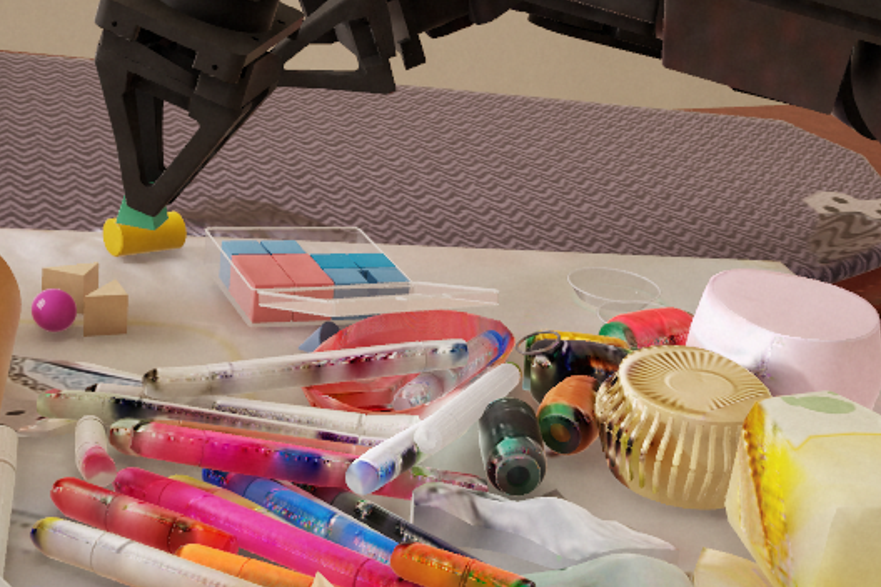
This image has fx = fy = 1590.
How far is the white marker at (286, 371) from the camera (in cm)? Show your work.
Real span: about 10.3 cm
Edge pixels: (143, 387), (381, 362)
Span in pixels = sqrt((381 - 143)^2 + (387 - 362)^2) = 239 px
Distance from the camera = focal length * real span / span in pixels = 1590 * 10.3 / 239 = 68.5 cm
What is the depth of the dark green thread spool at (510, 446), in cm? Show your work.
Real span: about 2.6 cm
Edge pixels: (481, 453), (542, 440)
Span in pixels = sqrt((542 - 481)^2 + (453 - 440)^2) = 62 px
Distance from the camera = focal length * real span / span in pixels = 1590 * 2.6 / 62 = 66.7 cm
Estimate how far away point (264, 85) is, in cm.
72.6
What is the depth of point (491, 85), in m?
2.012
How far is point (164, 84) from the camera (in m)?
0.694
